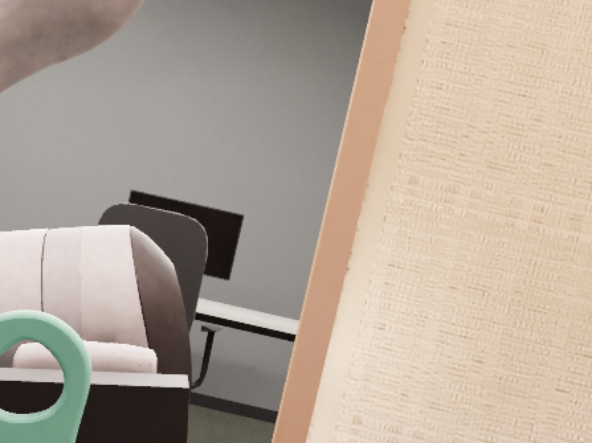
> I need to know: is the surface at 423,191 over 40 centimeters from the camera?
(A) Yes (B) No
A
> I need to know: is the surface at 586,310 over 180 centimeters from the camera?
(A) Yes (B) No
B
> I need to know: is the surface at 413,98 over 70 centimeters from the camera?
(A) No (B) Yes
B
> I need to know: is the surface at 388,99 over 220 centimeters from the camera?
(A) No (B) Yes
A
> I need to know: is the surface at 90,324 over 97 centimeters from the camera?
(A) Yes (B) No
B
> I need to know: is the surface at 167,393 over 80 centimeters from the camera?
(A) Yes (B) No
B
